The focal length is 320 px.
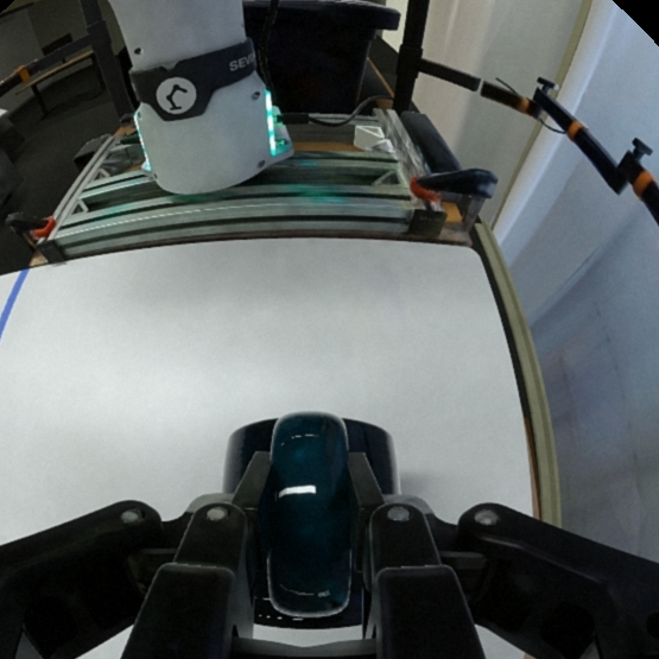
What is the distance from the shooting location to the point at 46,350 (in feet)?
0.822

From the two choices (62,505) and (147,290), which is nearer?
(62,505)

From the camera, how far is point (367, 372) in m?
0.261

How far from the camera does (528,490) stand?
0.704 feet

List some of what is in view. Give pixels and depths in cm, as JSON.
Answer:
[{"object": "dark tub", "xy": [384, 20], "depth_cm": 30.5}]

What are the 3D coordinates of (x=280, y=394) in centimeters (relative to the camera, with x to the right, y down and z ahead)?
(-3.9, 5.2, 24.8)

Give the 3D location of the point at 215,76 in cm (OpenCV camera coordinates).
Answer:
(-9.1, -21.5, 19.6)

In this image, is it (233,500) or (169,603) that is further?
(233,500)

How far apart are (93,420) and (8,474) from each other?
142 millimetres

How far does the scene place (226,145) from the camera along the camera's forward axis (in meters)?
0.259

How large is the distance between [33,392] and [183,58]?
0.352 meters

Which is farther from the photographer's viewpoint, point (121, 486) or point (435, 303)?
point (435, 303)

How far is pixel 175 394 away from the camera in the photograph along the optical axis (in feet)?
0.792

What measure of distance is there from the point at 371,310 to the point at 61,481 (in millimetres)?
337

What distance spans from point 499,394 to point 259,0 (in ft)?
1.844

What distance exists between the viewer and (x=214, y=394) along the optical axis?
24.4 centimetres

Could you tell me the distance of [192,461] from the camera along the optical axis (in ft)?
0.711

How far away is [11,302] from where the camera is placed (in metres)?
0.279
